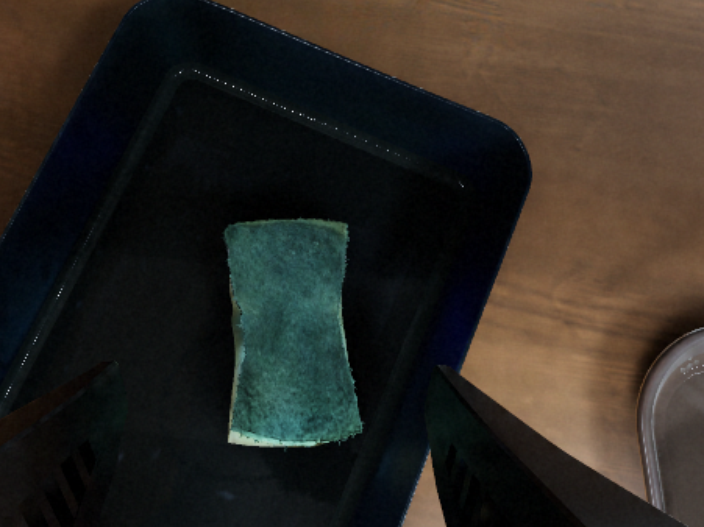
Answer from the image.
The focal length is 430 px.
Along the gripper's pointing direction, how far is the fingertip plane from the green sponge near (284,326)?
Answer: about 7.6 centimeters
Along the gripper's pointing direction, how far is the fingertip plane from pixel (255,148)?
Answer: about 14.8 centimeters
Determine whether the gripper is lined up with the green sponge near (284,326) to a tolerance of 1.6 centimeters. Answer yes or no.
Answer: no
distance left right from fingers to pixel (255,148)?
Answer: left 1.8 centimeters
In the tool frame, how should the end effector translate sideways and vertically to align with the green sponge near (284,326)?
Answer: left 0.2 centimeters / down 3.7 centimeters
